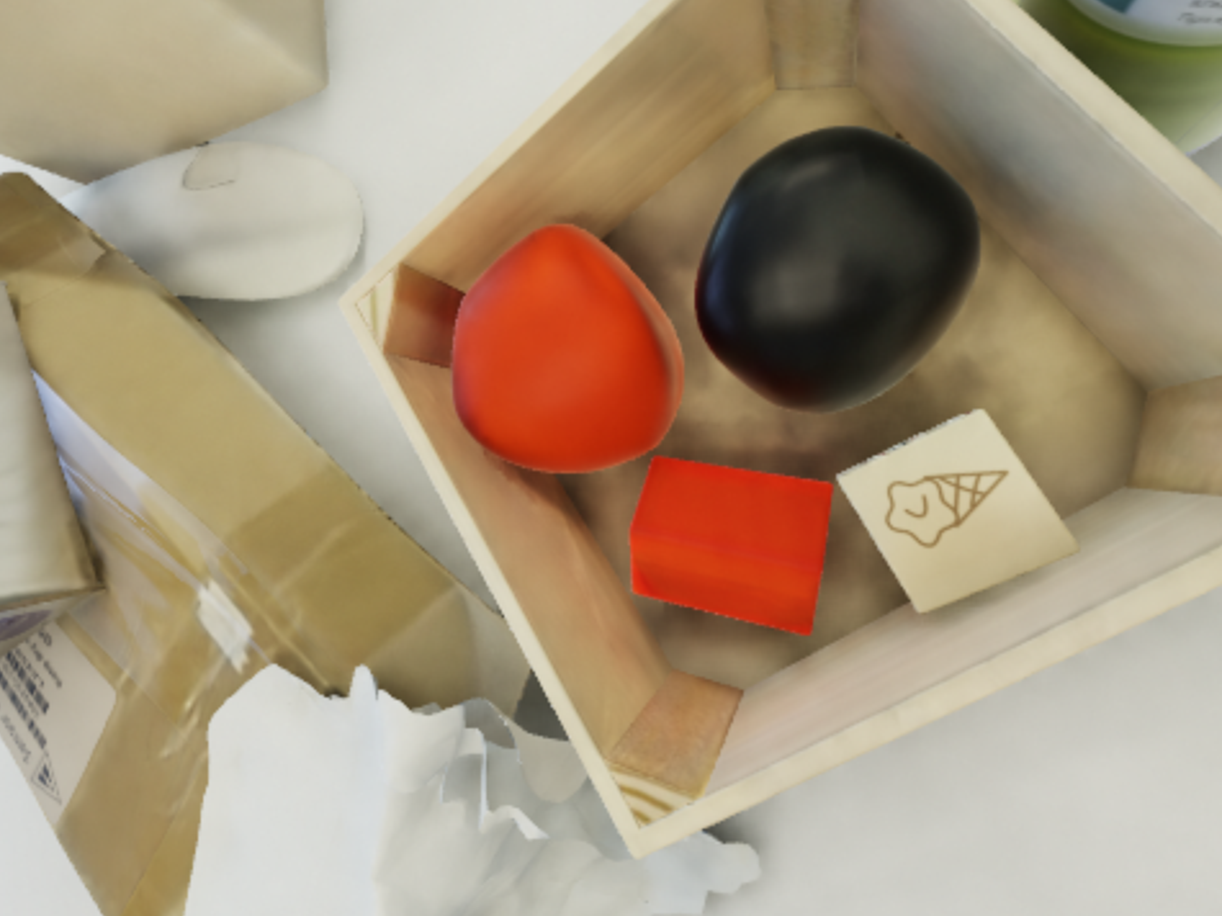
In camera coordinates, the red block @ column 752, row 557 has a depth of 5 inches.
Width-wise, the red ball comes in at 2 inches.
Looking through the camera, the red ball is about 5 inches away.
